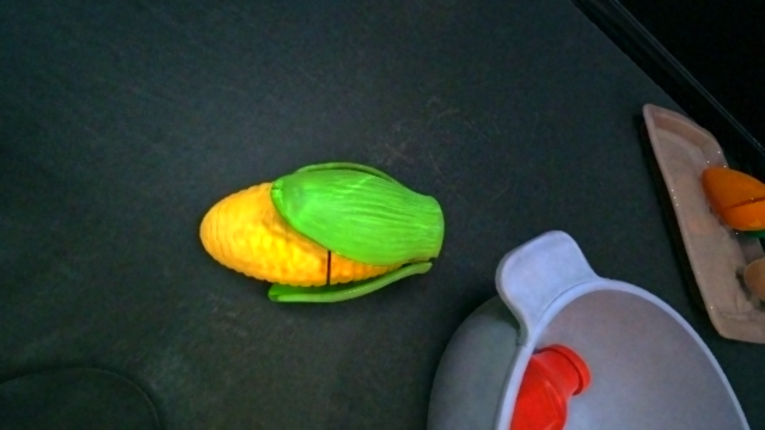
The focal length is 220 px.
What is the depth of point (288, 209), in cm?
5.8
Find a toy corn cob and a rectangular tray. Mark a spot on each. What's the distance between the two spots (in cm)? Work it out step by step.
Toy corn cob: pixel (371, 214), depth ≈ 6.6 cm
Rectangular tray: pixel (684, 153), depth ≈ 24.9 cm
Gap in the image plane ≈ 34.5 cm
Depth gap = 24.9 − 6.6 = 18.3 cm
Distance = √(gap in the image plane² + depth gap²) = √(34.5² + 18.3²) = 39.1 cm
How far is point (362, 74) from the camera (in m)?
0.133
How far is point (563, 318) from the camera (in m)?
0.115
